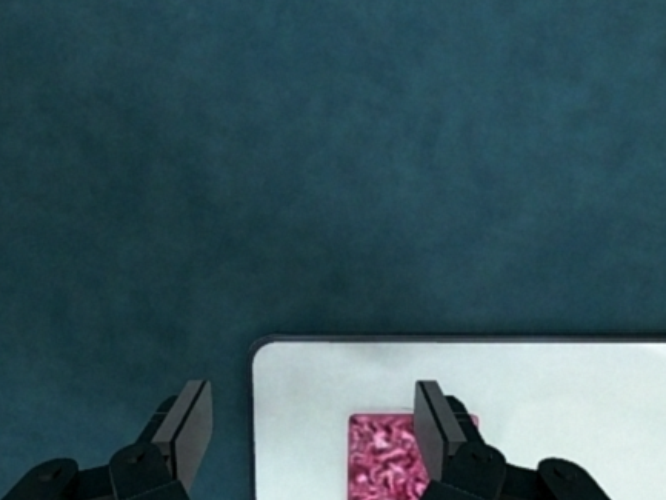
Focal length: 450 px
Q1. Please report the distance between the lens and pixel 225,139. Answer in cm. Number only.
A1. 18.1

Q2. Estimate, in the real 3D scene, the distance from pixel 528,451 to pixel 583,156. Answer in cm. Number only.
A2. 13.0

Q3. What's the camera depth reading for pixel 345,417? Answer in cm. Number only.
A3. 20.0

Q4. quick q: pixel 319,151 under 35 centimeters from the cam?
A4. yes

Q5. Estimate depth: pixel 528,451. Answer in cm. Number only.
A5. 20.5

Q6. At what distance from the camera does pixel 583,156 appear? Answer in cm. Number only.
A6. 18.5

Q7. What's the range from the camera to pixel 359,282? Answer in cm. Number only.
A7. 19.4

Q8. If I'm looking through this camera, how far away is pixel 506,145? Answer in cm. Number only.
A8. 18.3

